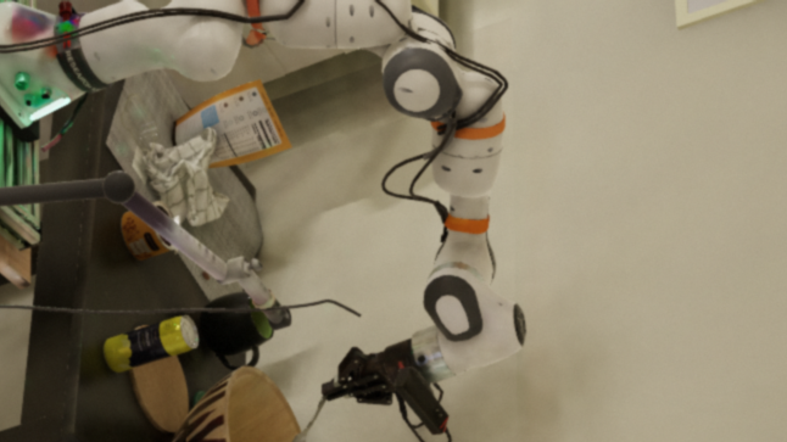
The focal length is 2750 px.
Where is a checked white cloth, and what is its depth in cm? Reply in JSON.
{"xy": [189, 178], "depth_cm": 468.7}
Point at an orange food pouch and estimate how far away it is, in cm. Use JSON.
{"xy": [241, 133], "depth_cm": 477.8}
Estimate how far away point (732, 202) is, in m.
4.530
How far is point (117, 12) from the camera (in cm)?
413.1
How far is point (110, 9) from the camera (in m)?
4.147
